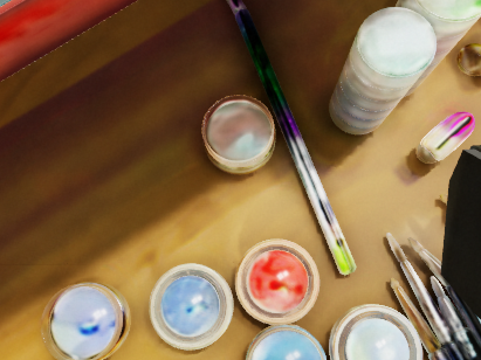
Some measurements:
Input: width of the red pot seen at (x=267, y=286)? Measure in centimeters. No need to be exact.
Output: 3 centimetres
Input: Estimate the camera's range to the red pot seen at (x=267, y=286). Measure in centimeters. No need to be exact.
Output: 20 centimetres
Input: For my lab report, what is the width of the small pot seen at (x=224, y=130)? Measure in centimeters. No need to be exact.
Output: 4 centimetres
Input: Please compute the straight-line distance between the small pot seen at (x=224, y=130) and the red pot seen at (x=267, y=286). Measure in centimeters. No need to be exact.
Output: 8 centimetres
